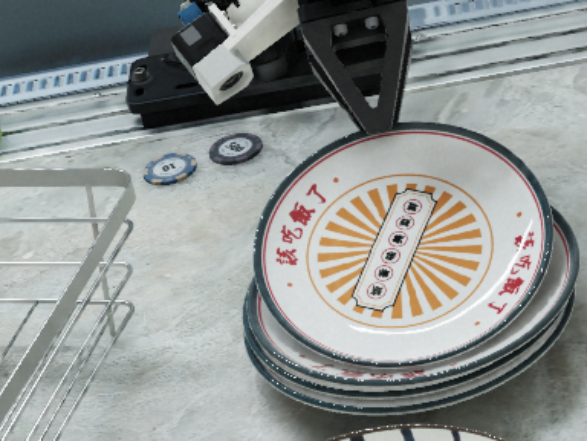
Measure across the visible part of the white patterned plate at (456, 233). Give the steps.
Real size: about 18.1 cm
Edges: (255, 279), (551, 211)
Size in the image = sqrt((551 - 255)^2 + (279 - 211)^2) = 304 px
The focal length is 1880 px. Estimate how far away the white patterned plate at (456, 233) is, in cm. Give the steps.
Depth = focal length * real size / size in the image = 1880 * 18.1 / 304 = 111.9 cm
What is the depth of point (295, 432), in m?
1.080
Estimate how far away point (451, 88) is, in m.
1.381
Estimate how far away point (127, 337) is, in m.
1.191
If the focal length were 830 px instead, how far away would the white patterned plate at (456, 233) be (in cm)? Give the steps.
Depth = focal length * real size / size in the image = 830 * 18.1 / 304 = 49.4 cm
